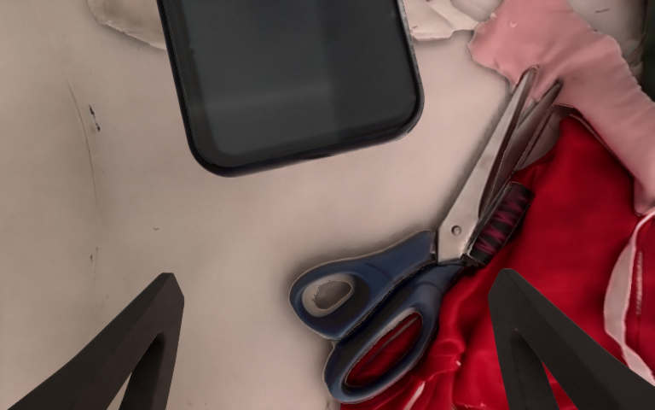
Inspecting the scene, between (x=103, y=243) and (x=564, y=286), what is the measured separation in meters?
0.286

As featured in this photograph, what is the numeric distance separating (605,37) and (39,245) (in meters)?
0.379

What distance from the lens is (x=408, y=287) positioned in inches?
9.81

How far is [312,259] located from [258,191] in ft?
0.186

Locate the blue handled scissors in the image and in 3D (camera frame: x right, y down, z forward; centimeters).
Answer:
(399, 303), at (4.6, 6.2, 24.8)

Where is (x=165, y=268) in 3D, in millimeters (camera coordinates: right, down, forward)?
(-107, 42, 258)

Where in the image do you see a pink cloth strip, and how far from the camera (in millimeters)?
(583, 84), 238 millimeters

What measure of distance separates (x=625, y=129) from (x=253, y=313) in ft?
0.791

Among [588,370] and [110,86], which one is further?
[110,86]

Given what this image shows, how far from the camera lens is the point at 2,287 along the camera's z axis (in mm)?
258

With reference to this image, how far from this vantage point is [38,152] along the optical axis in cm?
25.6

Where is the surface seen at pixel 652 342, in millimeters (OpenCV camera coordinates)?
(175, 74, 211)

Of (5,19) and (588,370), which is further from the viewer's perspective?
(5,19)

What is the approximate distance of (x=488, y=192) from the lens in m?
0.252

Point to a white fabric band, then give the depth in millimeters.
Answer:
[614, 318], 209 millimeters

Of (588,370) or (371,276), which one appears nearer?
(588,370)

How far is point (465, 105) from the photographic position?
25.7cm

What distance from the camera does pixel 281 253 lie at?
259 mm

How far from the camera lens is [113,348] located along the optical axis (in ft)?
0.260

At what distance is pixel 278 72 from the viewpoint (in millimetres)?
133
